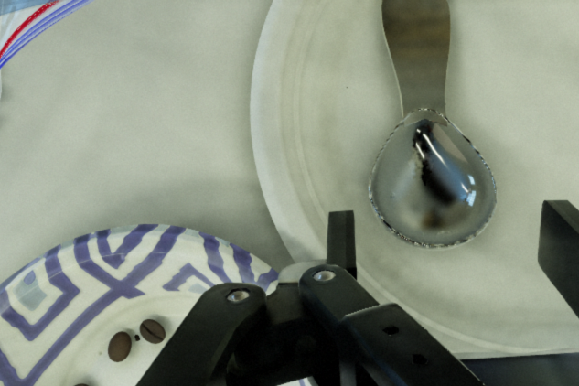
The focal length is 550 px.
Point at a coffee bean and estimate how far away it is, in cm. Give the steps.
Pixel: (148, 333)
Opposite edges: (142, 321), (162, 341)
Size in the image = √((162 - 142)² + (341 - 321)²) = 28 px
Physical size ≈ 1.1 cm
Depth = focal length × physical size / size in the image = 550 × 1.1 / 28 = 21.6 cm
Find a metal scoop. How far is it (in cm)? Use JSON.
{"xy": [436, 187], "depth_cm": 22.4}
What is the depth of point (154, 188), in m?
0.231
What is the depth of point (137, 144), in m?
0.234
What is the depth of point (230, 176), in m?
0.231
